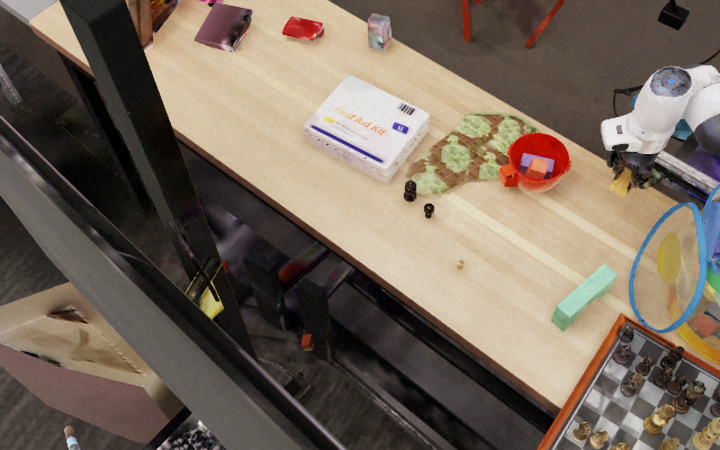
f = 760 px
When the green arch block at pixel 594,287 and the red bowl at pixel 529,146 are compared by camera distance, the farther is the red bowl.
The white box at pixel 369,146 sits 182cm from the camera.
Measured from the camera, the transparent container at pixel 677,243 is 153cm away.
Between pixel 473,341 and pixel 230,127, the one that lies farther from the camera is pixel 230,127.
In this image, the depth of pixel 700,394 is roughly 143cm.
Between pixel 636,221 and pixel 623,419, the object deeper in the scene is pixel 636,221.
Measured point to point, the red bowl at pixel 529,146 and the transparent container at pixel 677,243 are 45cm apart.
